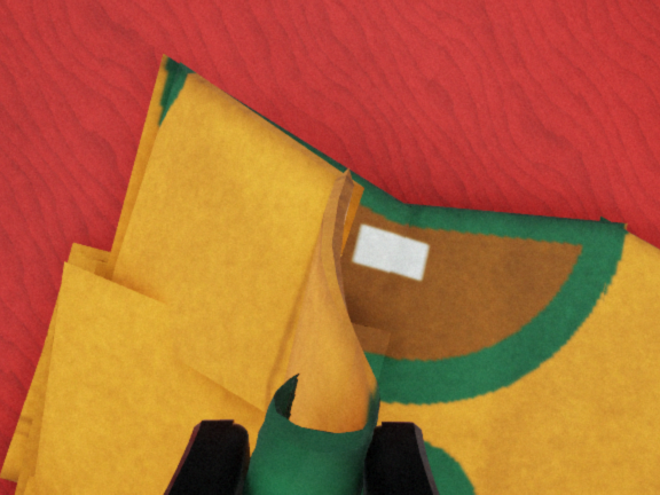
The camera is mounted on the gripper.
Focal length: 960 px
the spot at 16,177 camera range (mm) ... 309
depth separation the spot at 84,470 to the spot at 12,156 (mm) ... 46
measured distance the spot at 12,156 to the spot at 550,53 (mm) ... 187
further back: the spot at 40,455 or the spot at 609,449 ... spot at 609,449
